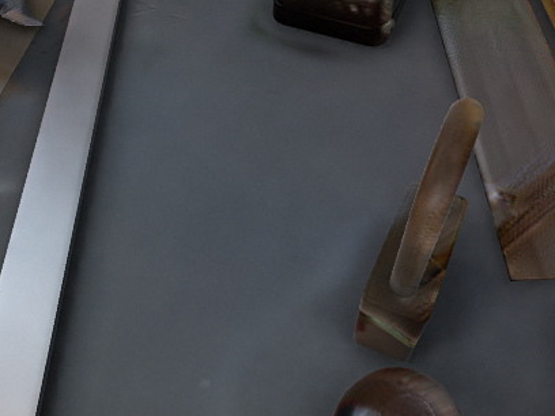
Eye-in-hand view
How far is the flat metal blade at (524,93) from where the picture was taken (cm)? Number only. Answer: 26.5
depth of point (40,234)
I need it in cm. Number only. Answer: 22.5
Need depth of the long metal ruler at (10,377) from the camera. I need it in cm. Number only. Answer: 19.2
